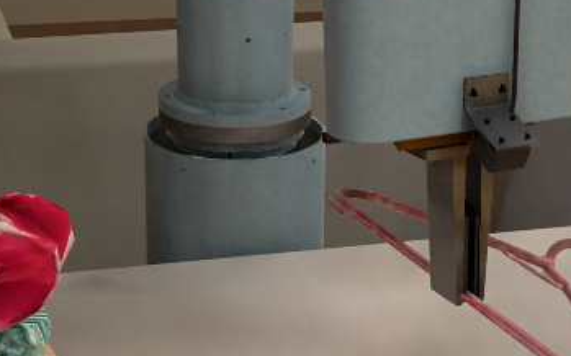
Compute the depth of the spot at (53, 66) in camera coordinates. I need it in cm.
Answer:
Estimated at 174.1 cm.
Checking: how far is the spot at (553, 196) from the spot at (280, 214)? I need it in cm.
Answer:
78.1 cm
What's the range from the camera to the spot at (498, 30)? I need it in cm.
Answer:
Approximately 70.7 cm.
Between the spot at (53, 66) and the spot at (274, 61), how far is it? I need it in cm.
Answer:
That's roughly 65.9 cm.
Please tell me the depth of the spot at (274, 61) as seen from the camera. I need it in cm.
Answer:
Estimated at 114.9 cm.
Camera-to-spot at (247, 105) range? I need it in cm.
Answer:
Roughly 114.9 cm.
